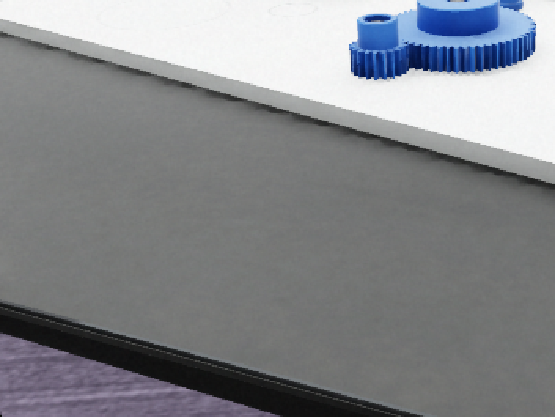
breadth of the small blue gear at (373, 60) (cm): 2.3
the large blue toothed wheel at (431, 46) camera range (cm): 37.0
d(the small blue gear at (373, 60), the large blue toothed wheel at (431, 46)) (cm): 2.3
